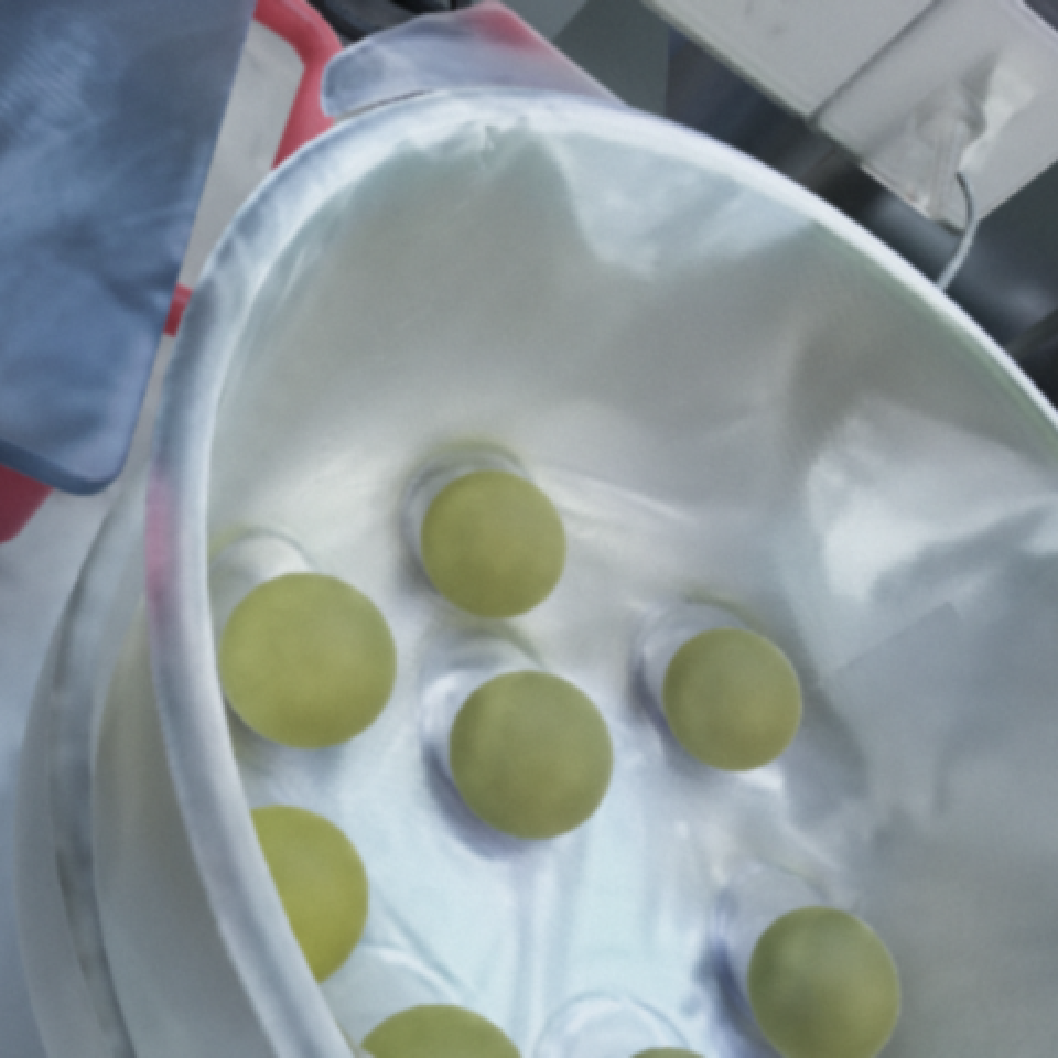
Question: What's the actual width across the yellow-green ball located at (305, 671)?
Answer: 33mm

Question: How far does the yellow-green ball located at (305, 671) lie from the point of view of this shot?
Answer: 279mm

